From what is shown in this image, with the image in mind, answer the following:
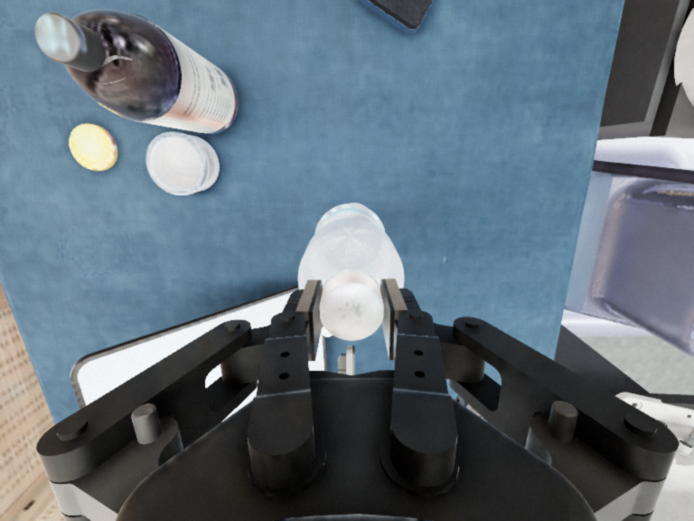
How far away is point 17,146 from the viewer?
1.167ft

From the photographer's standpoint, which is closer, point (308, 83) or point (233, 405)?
point (233, 405)

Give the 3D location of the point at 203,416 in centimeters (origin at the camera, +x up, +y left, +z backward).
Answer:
(-4.6, 4.2, -9.5)

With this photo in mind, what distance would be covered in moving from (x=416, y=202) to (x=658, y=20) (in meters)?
0.31

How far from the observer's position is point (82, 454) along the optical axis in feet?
0.22

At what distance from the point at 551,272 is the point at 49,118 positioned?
597 millimetres

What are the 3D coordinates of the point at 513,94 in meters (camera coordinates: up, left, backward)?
(0.173, -0.174, -0.336)

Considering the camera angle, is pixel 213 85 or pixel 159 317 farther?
pixel 159 317

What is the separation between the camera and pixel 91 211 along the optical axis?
0.38 m

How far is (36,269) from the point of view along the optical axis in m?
0.40

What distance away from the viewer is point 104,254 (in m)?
0.39

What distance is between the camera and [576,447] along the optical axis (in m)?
0.07

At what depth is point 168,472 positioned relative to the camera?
0.199 ft

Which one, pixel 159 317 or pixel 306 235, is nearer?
pixel 306 235

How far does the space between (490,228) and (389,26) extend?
0.784 ft

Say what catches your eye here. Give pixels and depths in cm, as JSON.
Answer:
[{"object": "yellow round lid", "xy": [98, 148], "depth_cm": 34.8}, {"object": "clear water bottle", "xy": [341, 234], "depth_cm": 17.2}, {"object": "small clear jar", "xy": [214, 163], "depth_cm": 34.5}]

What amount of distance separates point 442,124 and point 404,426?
1.144ft

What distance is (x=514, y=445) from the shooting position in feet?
0.21
